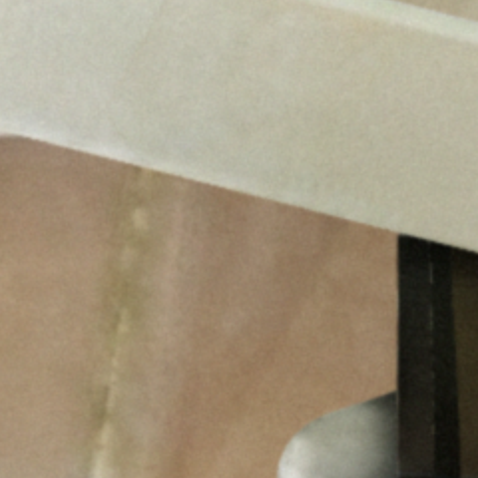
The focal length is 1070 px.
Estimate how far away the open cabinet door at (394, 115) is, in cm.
12.0
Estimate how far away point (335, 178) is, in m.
0.120
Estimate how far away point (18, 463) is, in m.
1.109
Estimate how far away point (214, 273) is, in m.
1.086
